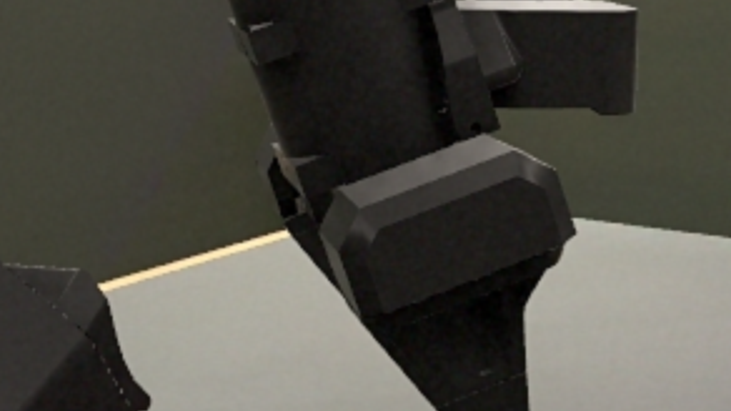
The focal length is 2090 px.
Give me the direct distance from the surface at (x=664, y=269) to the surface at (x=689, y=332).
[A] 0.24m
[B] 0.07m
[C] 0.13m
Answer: C
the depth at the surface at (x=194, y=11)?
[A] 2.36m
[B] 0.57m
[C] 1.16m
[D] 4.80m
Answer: A
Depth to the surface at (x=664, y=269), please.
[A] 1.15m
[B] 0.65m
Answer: A
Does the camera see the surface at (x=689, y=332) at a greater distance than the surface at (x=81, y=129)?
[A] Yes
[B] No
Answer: B
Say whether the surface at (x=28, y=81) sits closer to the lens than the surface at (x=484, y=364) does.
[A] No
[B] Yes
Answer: A
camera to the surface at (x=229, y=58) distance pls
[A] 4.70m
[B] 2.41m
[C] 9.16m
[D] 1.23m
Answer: B
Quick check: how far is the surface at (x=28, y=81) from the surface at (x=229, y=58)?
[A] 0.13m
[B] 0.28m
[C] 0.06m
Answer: B
